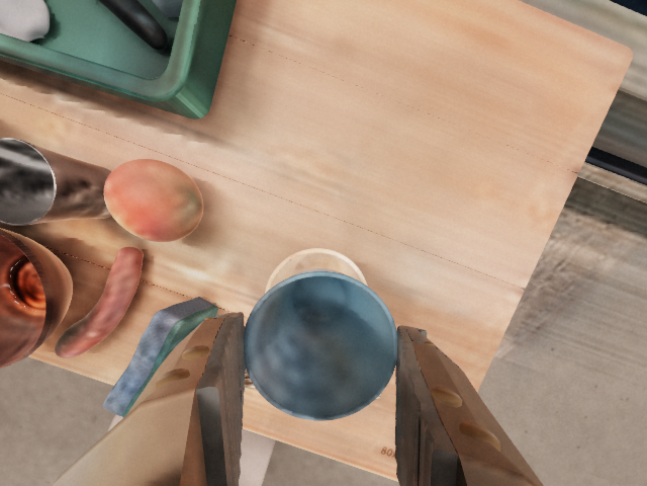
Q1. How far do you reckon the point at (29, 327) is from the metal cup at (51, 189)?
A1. They're about 6.5 in apart.

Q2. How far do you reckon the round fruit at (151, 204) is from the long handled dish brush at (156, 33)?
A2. They're about 7.3 in apart.

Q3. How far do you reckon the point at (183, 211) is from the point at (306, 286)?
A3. They're about 5.6 in apart.

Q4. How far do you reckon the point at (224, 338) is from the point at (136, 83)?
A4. They're about 9.1 in apart.

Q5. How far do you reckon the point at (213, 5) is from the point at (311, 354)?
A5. They're about 12.6 in apart.

